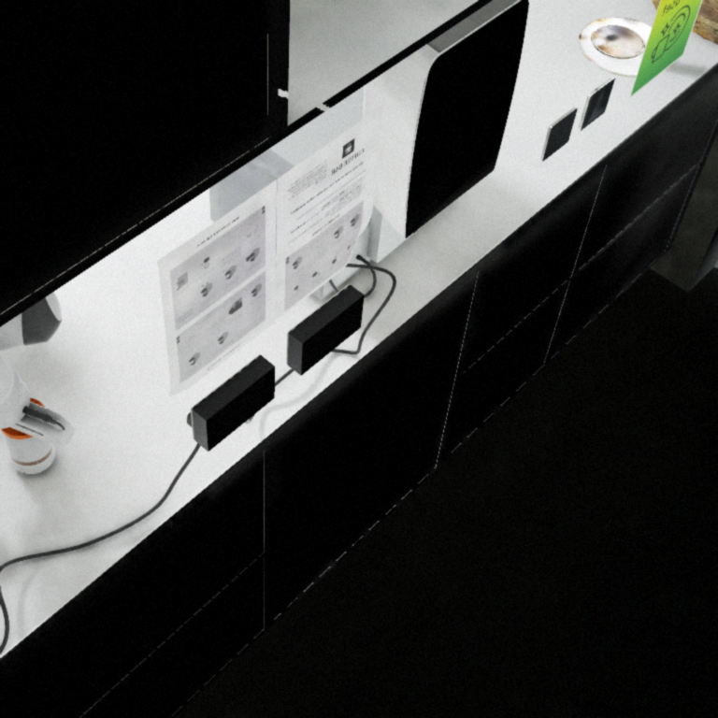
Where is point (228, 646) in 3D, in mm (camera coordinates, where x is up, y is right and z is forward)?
(-615, -279, 2483)

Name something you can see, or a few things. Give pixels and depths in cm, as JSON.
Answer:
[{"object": "white can", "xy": [29, 456], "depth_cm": 187.6}]

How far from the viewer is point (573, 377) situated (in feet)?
10.716

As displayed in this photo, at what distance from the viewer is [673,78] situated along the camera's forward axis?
2.675 metres

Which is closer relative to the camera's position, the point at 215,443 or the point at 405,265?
the point at 215,443

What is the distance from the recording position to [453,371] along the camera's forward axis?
256.4 centimetres

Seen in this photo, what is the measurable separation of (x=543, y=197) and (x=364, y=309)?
1.623 ft

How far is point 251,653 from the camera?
8.880ft

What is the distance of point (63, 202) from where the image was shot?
48.62 inches

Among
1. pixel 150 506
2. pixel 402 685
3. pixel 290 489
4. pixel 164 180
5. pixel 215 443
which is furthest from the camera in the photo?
pixel 402 685

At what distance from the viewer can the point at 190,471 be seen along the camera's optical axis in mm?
1948

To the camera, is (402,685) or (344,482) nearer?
(344,482)

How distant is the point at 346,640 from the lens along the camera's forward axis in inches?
107.88

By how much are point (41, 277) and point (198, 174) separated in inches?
9.22

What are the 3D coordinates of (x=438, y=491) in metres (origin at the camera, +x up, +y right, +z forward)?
(-0.343, 0.207, 3.009)

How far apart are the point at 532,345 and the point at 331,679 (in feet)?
3.117

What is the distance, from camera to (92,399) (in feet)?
6.641

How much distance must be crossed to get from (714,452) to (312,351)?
1.669 m
